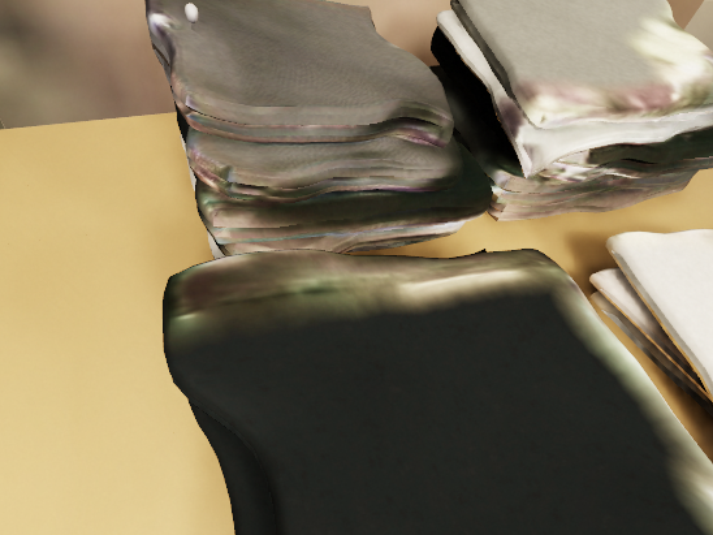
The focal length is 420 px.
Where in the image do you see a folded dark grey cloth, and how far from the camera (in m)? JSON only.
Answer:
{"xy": [249, 54], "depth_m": 0.211}

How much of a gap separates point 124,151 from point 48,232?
94 mm

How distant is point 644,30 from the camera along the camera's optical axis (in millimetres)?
324

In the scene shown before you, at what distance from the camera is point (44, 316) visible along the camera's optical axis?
20.9cm

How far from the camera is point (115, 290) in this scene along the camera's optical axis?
0.227 m

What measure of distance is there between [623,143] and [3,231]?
1.251 ft

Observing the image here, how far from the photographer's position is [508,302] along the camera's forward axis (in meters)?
0.186

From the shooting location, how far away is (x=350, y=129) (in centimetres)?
21.2

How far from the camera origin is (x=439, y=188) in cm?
22.9

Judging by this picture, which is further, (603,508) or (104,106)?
(104,106)

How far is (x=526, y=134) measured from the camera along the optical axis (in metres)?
0.261

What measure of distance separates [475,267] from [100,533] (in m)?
0.191

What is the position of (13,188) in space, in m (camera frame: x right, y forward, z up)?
(-0.239, 0.266, 0.056)

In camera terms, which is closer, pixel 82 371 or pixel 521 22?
pixel 82 371

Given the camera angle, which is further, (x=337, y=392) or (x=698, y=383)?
(x=698, y=383)

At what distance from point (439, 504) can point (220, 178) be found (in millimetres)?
154

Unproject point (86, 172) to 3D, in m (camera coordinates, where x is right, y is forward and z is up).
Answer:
(-0.198, 0.288, 0.070)

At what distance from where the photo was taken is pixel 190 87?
0.178m
